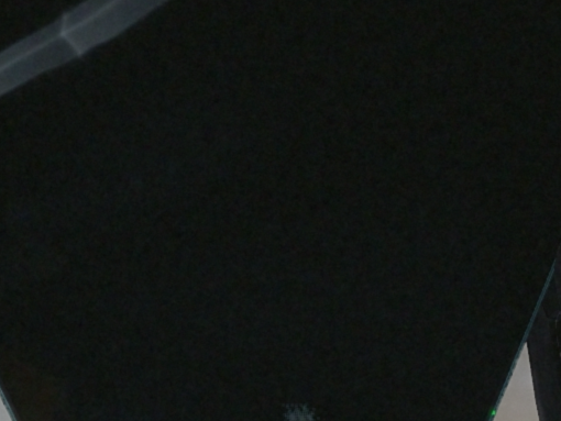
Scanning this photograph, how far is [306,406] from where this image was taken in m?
0.128

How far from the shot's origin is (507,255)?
102mm

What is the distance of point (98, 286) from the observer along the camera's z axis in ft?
0.336

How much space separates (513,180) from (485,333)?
0.098ft

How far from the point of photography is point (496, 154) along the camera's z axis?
89mm

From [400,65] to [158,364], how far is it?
57 millimetres

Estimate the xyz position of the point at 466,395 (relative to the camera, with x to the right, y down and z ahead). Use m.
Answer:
(0.027, 0.026, 0.128)

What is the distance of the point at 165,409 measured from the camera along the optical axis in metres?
0.127

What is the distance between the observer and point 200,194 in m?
0.091

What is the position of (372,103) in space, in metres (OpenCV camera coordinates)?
(0.009, -0.010, 0.082)

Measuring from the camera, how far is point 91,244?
9.6cm

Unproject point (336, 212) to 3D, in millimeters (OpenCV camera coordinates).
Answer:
(6, 0, 94)

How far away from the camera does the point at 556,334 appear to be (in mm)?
108

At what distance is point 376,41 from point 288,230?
1.06 inches

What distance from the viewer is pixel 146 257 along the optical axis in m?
0.099
